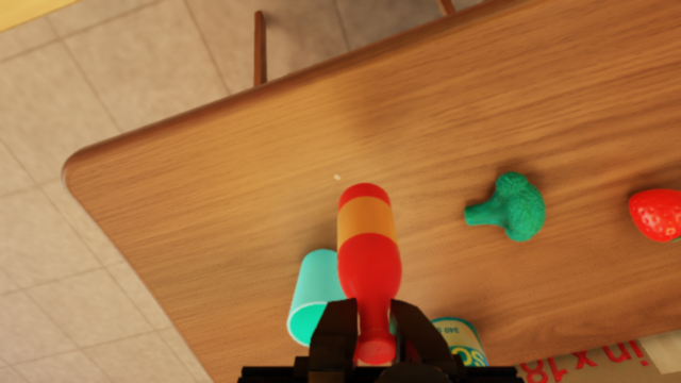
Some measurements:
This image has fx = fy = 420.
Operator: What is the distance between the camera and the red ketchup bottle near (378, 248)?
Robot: 0.200 metres
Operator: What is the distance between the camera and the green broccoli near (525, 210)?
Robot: 0.293 metres
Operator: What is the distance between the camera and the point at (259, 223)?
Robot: 0.335 metres
